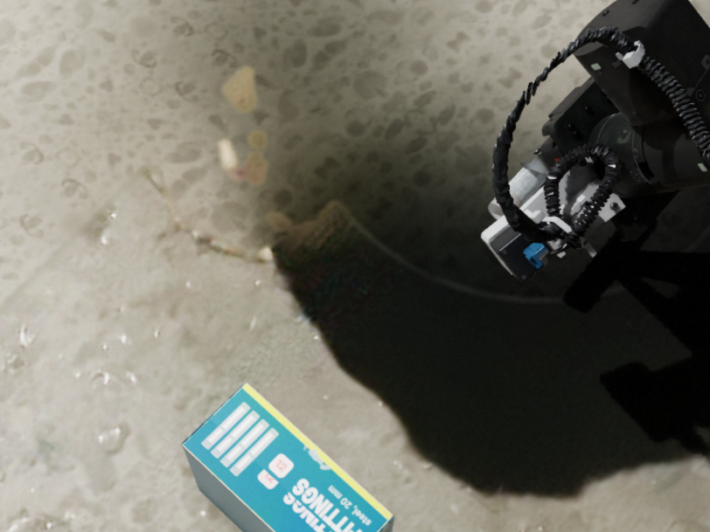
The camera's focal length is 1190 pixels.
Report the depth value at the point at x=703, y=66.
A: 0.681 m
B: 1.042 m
A
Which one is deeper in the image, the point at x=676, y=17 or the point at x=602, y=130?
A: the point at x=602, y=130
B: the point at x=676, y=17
A
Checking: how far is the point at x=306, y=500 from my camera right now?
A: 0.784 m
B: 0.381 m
A
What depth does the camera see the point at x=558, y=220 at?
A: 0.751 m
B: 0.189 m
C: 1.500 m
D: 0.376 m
A
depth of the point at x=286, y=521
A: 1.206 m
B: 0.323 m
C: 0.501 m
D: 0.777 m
D
